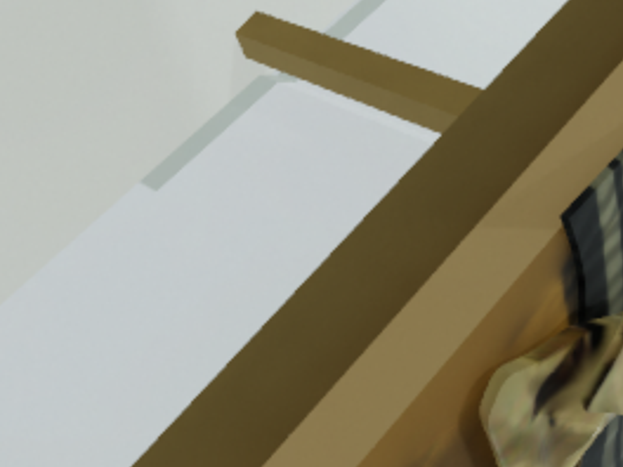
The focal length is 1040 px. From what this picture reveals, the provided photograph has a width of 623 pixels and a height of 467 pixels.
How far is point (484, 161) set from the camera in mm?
499

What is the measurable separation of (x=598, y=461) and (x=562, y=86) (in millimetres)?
213

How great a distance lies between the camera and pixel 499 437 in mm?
454

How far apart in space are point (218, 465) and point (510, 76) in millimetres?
243

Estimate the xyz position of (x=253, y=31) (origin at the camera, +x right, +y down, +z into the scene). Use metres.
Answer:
(-0.075, -0.256, 1.316)

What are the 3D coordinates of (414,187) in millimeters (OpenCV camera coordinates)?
(47, -22, 499)

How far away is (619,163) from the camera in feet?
1.489

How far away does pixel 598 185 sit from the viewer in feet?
1.467

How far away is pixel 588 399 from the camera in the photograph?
1.472 ft

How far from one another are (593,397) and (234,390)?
14.8cm

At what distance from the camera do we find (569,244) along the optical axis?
0.456 meters

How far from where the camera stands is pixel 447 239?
0.475m

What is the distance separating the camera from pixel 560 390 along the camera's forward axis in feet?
1.566
